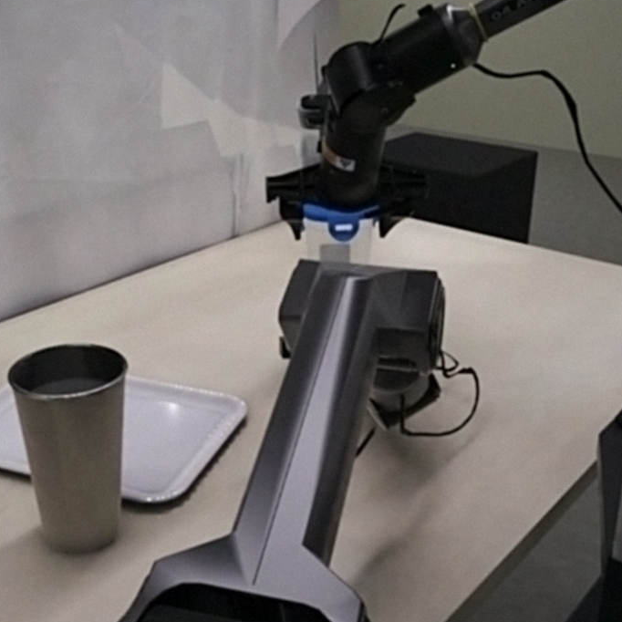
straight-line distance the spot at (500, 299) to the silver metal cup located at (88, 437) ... 693 mm
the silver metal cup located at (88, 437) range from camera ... 650 mm
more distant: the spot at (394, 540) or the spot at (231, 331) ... the spot at (231, 331)
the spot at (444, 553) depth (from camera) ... 713 mm
